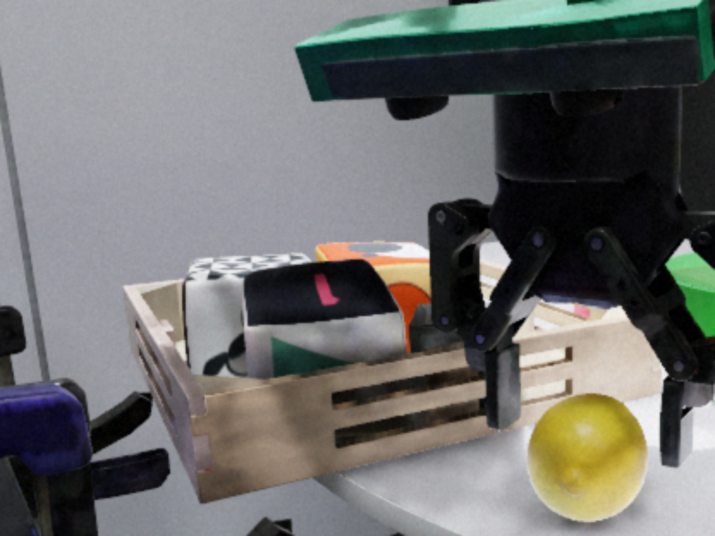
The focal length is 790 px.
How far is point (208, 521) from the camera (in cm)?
150.1
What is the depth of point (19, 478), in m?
0.476
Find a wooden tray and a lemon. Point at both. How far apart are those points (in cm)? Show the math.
Wooden tray: pixel (286, 447), depth: about 39.0 cm
Lemon: pixel (581, 457), depth: about 32.5 cm
Difference in the image plane: about 13.5 cm
Depth difference = 39.0 - 32.5 = 6.5 cm
Distance = sqrt(difference in the image plane^2 + depth difference^2) = sqrt(13.5^2 + 6.5^2) = 15.0 cm
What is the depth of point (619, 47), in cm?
20.6
